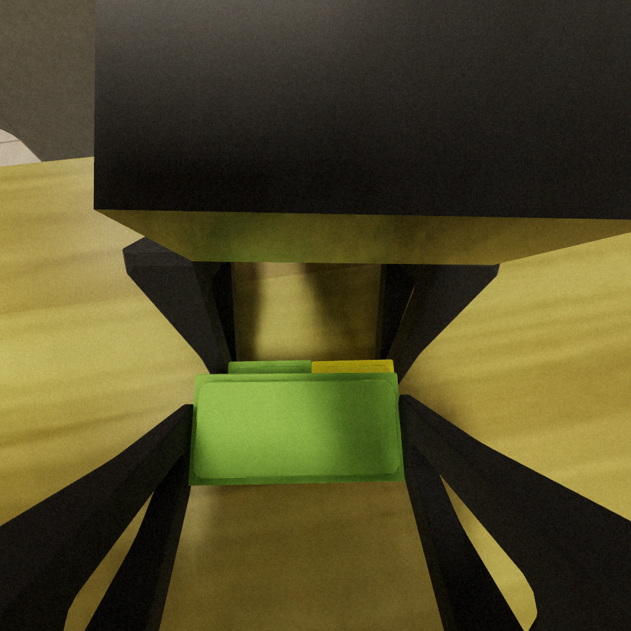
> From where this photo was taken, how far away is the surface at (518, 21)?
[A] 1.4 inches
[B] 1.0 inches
B
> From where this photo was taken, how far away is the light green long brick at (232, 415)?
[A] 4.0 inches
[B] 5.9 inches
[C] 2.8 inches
A
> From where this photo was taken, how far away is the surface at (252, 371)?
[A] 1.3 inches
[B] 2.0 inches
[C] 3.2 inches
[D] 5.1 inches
D
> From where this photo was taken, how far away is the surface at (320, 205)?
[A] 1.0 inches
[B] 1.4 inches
A
